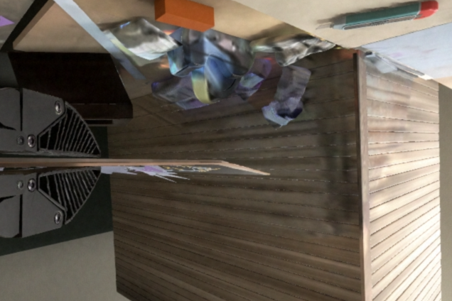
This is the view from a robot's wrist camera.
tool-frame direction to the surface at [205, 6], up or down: up
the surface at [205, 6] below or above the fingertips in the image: above
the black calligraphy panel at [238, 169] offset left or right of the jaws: right 3.8 inches
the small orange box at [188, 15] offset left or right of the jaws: right 1.0 inches
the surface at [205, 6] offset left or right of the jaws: right 1.9 inches
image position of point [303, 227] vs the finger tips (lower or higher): lower
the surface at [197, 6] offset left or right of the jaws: right 1.4 inches
